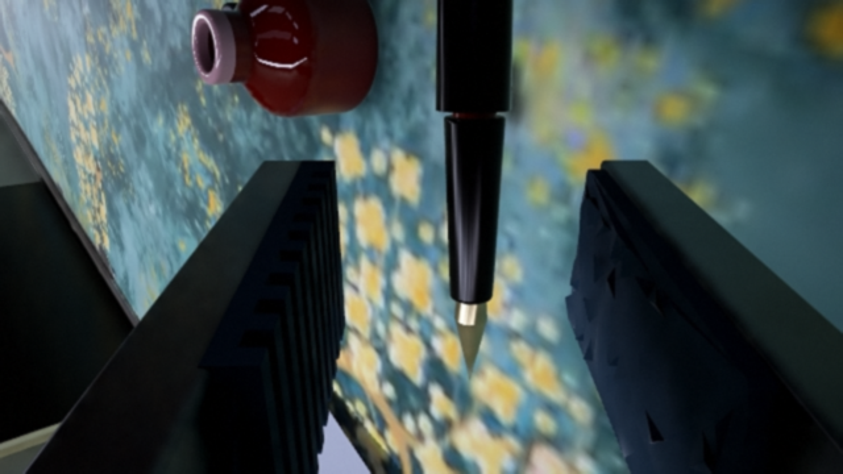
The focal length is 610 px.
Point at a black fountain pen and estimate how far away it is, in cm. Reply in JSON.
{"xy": [480, 194], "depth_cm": 9.3}
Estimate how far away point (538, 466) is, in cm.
18.4
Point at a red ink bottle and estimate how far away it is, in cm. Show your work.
Pixel: (253, 50)
Opposite edges: (193, 59), (378, 59)
Span in pixels = 378 - 193 = 185 px
Real span ≈ 5.7 cm
Depth = focal length × real span / span in pixels = 610 × 5.7 / 185 = 18.8 cm
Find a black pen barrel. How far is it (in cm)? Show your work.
Pixel: (488, 57)
Opposite edges: (436, 56), (512, 56)
Span in pixels = 512 - 436 = 76 px
Real span ≈ 1.1 cm
Depth = focal length × real span / span in pixels = 610 × 1.1 / 76 = 8.8 cm
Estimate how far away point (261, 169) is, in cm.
7.2
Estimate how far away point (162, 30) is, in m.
0.353
